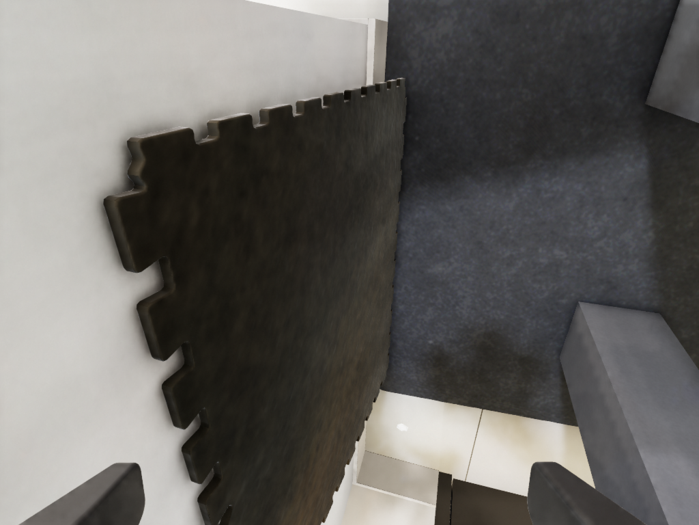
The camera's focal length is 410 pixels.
- For this image, determine the depth of the black mat at (292, 311).
- 38.7 centimeters
- Now determine: point (471, 465) or point (525, 334), which is farther from the camera?
- Point (471, 465)
- Which is farther away in this picture, point (387, 487) or point (451, 302)?
- Point (387, 487)
- How far from the camera would you say point (637, 163) is?
- 66.7 centimeters
- What's the camera depth reading for point (356, 519)?
- 101.2 centimeters
- Give me the range from the camera to point (308, 474).
- 52.5 centimeters
- Can you measure the black mat at (292, 311) to point (308, 474)?
- 26.4 centimeters
